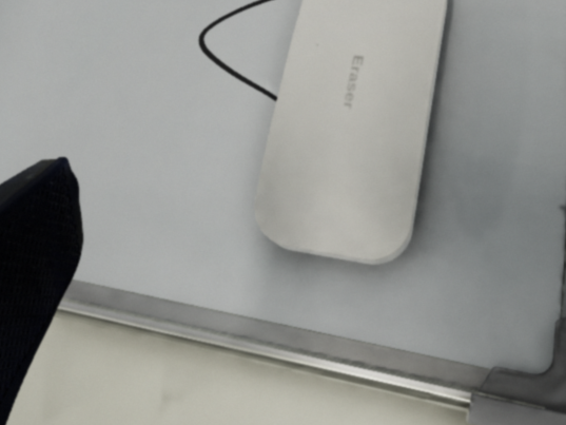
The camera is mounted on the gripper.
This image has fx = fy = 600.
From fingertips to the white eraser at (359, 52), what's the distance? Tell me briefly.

My estimate: 12.4 centimeters.

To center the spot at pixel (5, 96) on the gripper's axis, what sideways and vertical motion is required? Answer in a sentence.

It's 16.1 centimeters left and 5.4 centimeters down in the gripper's frame.

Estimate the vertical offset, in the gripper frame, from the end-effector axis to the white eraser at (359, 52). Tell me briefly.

The gripper should go 1.4 centimeters down.

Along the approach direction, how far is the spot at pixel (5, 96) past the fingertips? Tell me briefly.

16.5 centimeters more.

